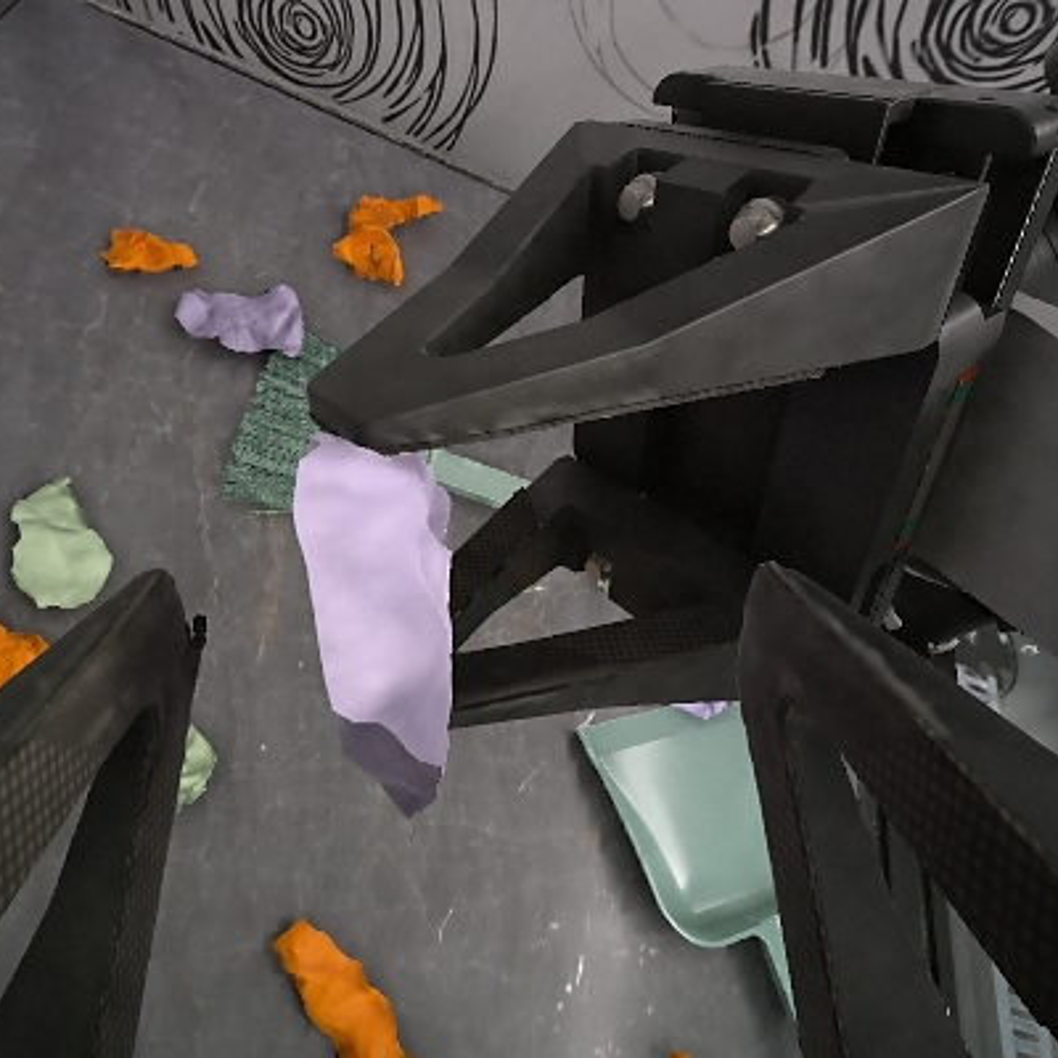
(1) Given the purple paper scrap located at (x=376, y=514) and the orange paper scrap located at (x=331, y=1001), return the one closer to the camera.
Solution: the purple paper scrap
(2) How far away does the green paper scrap located at (x=75, y=569) sit from the point where this was shot?
Solution: ~15.6in
(3) Measure longest side of the green paper scrap located at (x=75, y=569).
Solution: ~2.4in
